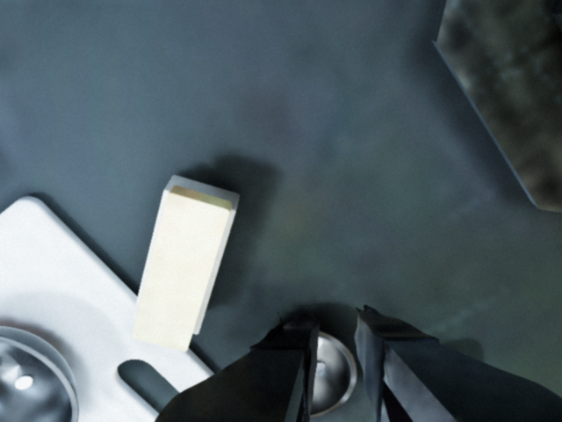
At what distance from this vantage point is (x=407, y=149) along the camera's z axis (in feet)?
0.812

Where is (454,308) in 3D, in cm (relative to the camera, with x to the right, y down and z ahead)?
(9.2, 5.1, 28.1)

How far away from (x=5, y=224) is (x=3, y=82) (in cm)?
6.6

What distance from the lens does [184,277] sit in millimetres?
238

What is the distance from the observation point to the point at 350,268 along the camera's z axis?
0.272 metres

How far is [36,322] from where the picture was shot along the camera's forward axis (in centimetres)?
27.8

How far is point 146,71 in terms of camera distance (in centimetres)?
23.6

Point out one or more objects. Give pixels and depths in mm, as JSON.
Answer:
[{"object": "yellow block", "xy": [182, 230], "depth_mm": 230}]

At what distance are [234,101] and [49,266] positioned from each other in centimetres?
12.2

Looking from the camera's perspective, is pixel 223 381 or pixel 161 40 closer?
pixel 223 381

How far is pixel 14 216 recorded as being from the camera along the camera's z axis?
0.838ft

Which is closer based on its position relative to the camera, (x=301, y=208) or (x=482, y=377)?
(x=482, y=377)

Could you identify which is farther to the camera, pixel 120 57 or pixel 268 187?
pixel 268 187

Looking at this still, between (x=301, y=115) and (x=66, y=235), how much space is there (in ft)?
0.411

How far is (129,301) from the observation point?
27.3 centimetres

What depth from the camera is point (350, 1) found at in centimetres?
22.3

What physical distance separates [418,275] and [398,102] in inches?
3.56

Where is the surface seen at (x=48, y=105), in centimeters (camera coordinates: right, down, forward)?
(-10.3, -4.7, 24.3)
